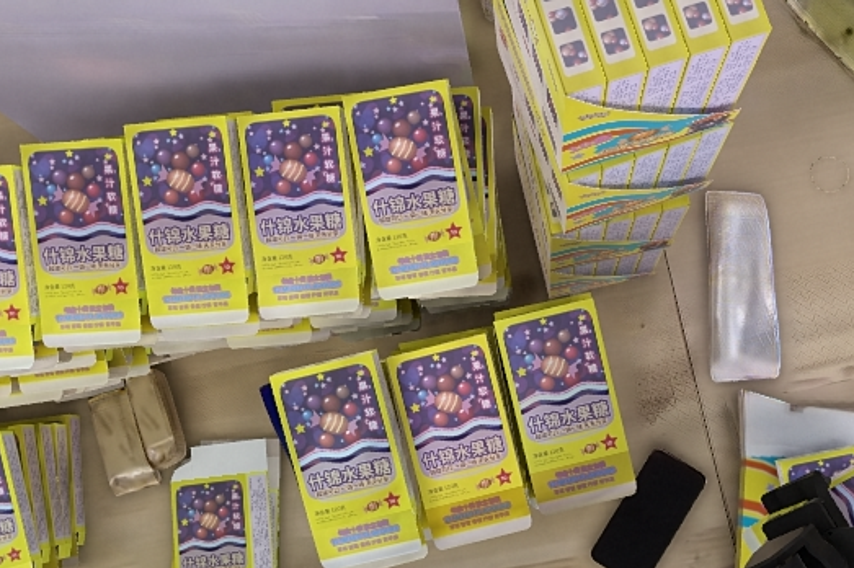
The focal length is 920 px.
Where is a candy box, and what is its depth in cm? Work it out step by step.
Location: (242, 567)
Opposite edges: (175, 540), (272, 534)
Span in the image = √((272 - 175)² + (540 - 534)²) = 97 px
True span ≈ 12.5 cm
Depth = focal length · true span / span in the image = 920 · 12.5 / 97 = 118.6 cm
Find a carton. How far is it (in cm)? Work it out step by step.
Location: (549, 361)
Opposite edges: (543, 310), (589, 504)
Span in the image = √((589 - 543)² + (504 - 310)²) = 199 px
True span ≈ 19.1 cm
Depth = focal length · true span / span in the image = 920 · 19.1 / 199 = 88.3 cm
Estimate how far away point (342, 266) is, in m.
0.874
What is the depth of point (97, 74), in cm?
104.0
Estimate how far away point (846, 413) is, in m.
1.134
